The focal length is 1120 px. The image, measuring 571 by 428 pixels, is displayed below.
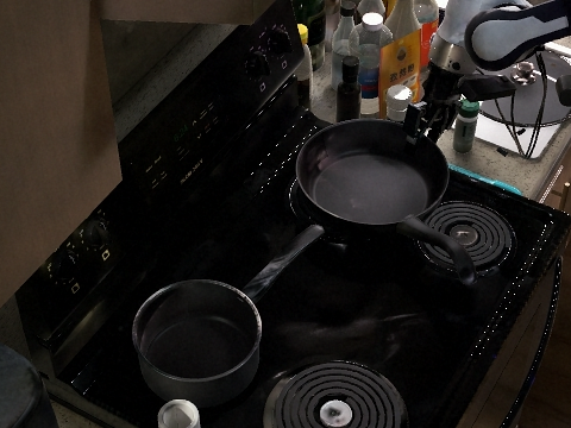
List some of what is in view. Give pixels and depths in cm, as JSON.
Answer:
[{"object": "frying pan", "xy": [386, 182], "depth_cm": 206.2}, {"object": "black pot", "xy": [206, 341], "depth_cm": 180.7}]

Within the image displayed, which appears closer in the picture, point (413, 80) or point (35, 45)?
point (35, 45)

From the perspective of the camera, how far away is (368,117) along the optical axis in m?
2.285

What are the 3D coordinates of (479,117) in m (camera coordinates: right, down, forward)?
(0.394, -0.196, 2.274)

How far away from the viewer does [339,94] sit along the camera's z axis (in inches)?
86.51

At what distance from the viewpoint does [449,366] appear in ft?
5.882

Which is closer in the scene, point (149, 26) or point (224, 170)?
point (149, 26)

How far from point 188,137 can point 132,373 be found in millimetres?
396

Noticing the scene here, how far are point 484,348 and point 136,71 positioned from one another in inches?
28.40

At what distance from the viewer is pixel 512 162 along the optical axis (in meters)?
2.194

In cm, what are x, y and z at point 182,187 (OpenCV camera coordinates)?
(-17.1, -4.4, 185.7)

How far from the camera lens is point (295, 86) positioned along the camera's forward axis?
7.075ft

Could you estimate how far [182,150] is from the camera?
183.9 centimetres

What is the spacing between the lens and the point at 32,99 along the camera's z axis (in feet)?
3.617

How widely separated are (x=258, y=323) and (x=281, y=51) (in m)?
0.544

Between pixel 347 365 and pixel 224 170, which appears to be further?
pixel 224 170

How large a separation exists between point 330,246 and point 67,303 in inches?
20.18

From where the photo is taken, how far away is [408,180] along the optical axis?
2.067 metres
